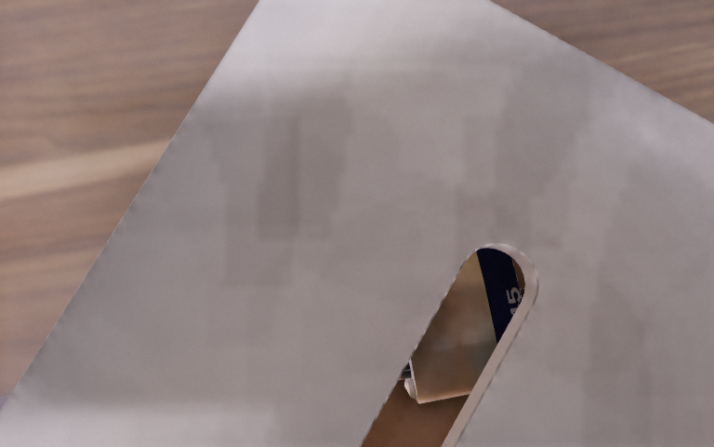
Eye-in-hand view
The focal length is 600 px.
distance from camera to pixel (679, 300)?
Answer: 12.4 cm
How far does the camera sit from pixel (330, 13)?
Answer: 13.1 cm
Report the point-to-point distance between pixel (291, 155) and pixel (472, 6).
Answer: 5.1 cm
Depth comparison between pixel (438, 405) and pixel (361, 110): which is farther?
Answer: Pixel (438, 405)
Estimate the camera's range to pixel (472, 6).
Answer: 13.1 cm
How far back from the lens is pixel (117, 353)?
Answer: 12.3 cm
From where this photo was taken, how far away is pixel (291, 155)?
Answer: 12.8 cm
